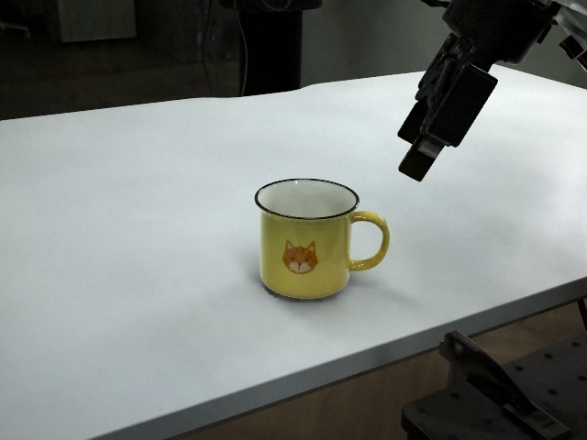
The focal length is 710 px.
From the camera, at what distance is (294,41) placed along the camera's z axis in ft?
7.49

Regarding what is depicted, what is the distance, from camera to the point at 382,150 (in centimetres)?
105.0

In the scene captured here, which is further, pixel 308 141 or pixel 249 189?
pixel 308 141

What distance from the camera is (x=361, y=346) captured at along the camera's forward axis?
590 millimetres

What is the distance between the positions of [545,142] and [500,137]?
2.65 inches

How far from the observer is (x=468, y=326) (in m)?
0.64

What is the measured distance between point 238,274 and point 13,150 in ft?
1.62

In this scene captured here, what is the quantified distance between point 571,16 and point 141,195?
53.4 centimetres

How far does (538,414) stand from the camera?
1.474ft

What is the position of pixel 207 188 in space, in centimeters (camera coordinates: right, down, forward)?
(-10.8, -4.0, 90.1)

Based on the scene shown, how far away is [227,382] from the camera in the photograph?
543 mm

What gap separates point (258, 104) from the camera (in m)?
1.27

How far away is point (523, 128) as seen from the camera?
116.6 cm

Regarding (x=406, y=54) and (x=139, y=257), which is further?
(x=406, y=54)

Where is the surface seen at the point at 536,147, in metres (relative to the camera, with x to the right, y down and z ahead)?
(0.368, -0.111, 1.080)

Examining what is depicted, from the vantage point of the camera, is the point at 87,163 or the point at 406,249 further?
the point at 87,163

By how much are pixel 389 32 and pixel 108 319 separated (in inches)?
80.91
